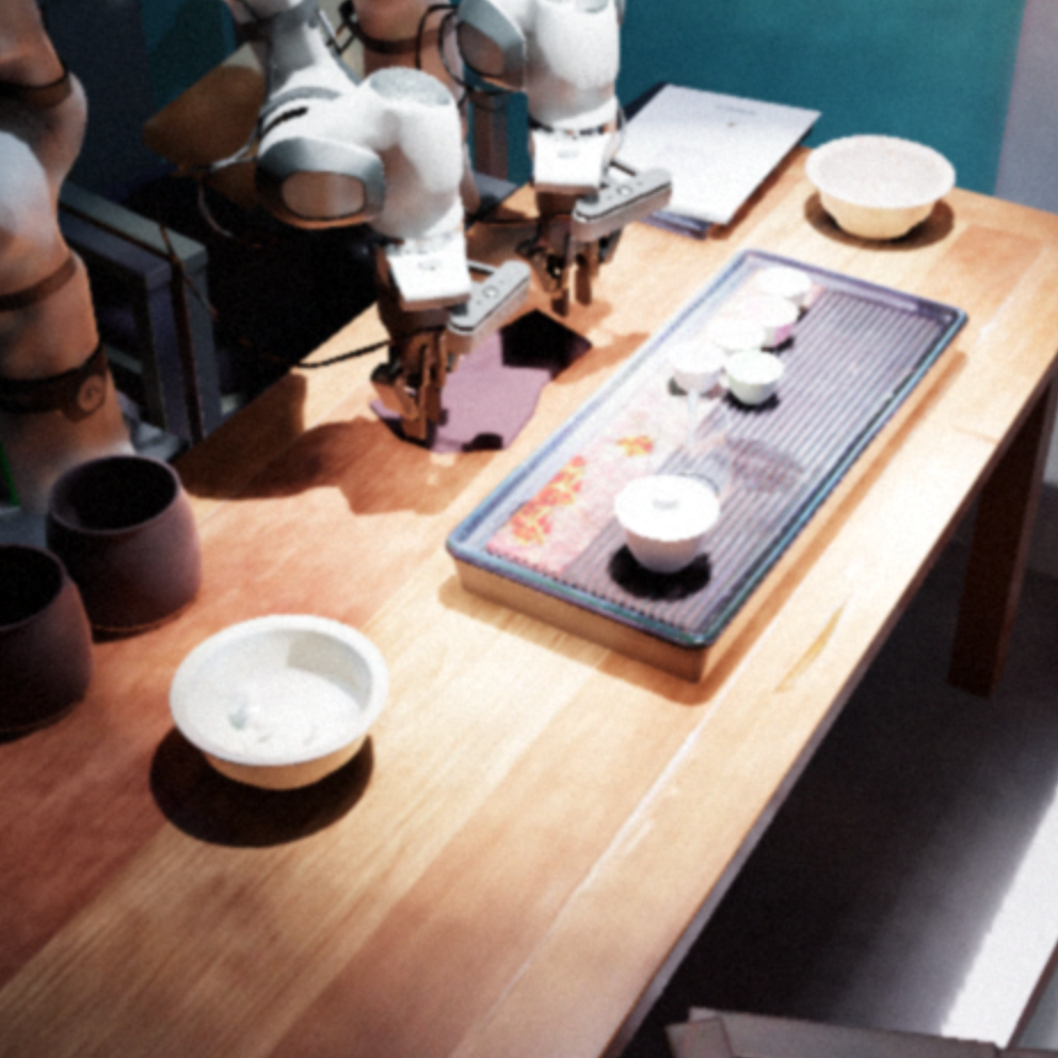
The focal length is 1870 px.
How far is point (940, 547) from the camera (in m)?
1.759
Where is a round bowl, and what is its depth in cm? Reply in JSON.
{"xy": [270, 720], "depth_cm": 152.2}
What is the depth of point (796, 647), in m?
1.613
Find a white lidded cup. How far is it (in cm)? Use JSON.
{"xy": [675, 551], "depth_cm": 158.0}
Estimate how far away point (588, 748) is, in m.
1.515
